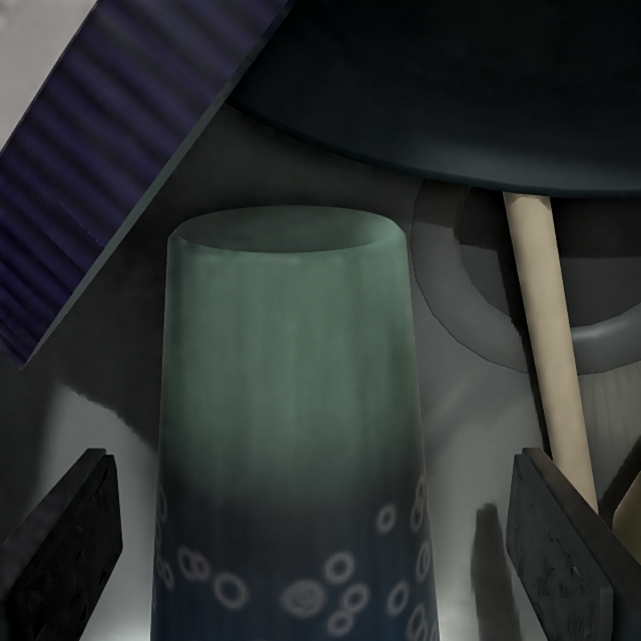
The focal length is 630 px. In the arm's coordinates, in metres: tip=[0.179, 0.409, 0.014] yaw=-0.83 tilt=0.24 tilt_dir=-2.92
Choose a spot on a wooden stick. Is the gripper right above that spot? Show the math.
Wooden stick: at (544, 264)
Spot straight below the gripper: (338, 364)
Error right in the image ≈ 0.053 m
Error up in the image ≈ 0.038 m
Image right, in the arm's axes = (cos(yaw), sin(yaw)) = (cos(-0.83), sin(-0.83)) = (0.675, -0.738)
Image up, in the arm's axes = (-sin(yaw), cos(yaw)) = (0.738, 0.675)
Move = error right · image right + error up · image up = 0.053 · (0.675, -0.738) + 0.038 · (0.738, 0.675) = (0.064, -0.013) m
Target = tip + move = (0.179, 0.409) + (0.064, -0.013) = (0.243, 0.396) m
Distance to move = √(0.064² + (-0.013)²) = 0.065 m
Lined up (within 0.02 m)? 0.065 ≥ 0.02, so no
